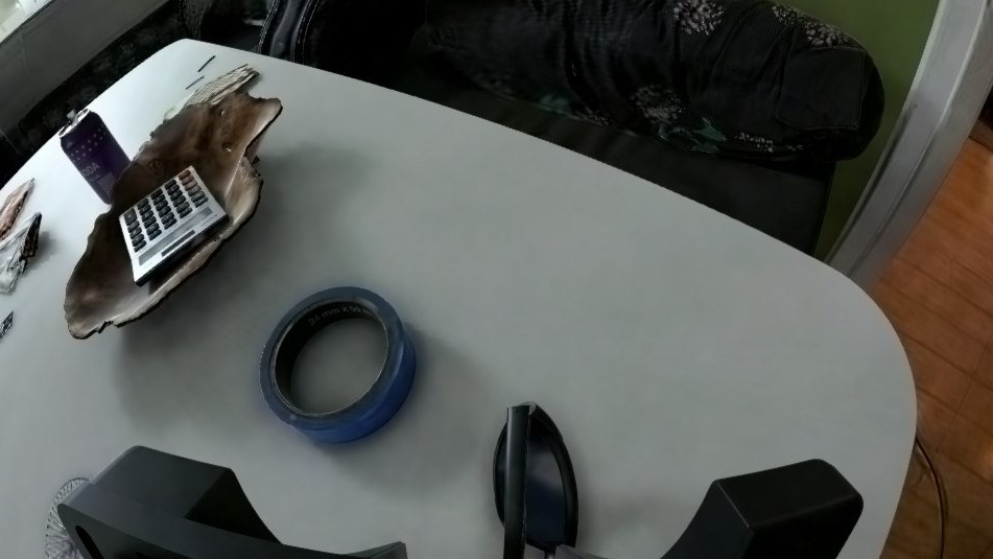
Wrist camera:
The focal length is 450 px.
Input: Along the approach direction, how far is the black sunglasses past the fingertips? Answer in centimetres. Leave out the unit.
Output: 5.2
Input: How much left-right adjustment before the fingers are lined up with the black sunglasses? Answer in centimetres. Leave out the unit. Use signs: + is right.
Output: 3.2
Input: Which one, up or down in the camera frame, makes the tool point straight at the grey calculator?
Output: up
Input: How far left or right should I steer the arm to line up with the grey calculator? Answer in centimetres. Leave out the unit. Positive means right.
Output: -29.4
